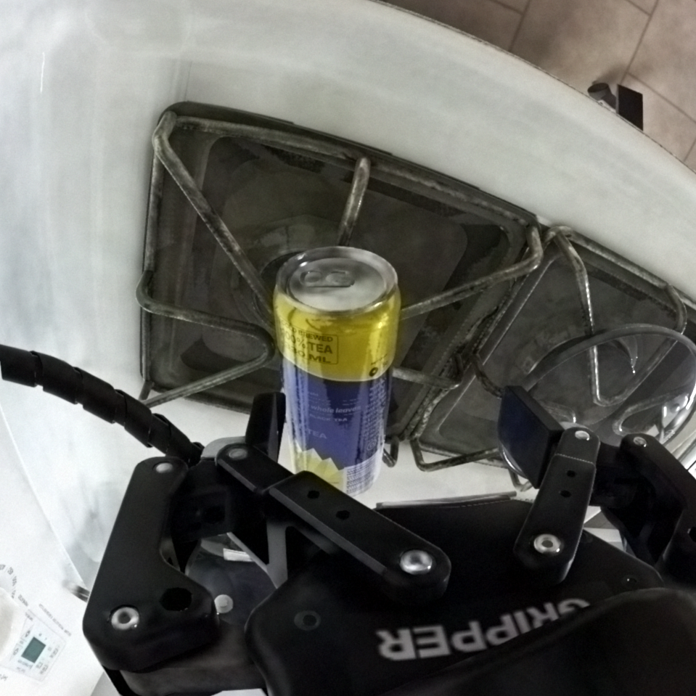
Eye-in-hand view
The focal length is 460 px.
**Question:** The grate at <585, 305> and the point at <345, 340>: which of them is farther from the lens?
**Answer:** grate at <585, 305>

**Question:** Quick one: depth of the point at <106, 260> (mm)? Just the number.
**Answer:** 262

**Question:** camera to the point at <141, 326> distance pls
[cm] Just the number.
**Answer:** 29.8

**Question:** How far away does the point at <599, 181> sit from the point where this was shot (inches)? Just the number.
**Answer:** 8.8

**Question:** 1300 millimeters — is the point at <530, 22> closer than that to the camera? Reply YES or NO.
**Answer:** YES

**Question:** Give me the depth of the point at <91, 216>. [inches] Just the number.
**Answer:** 9.4

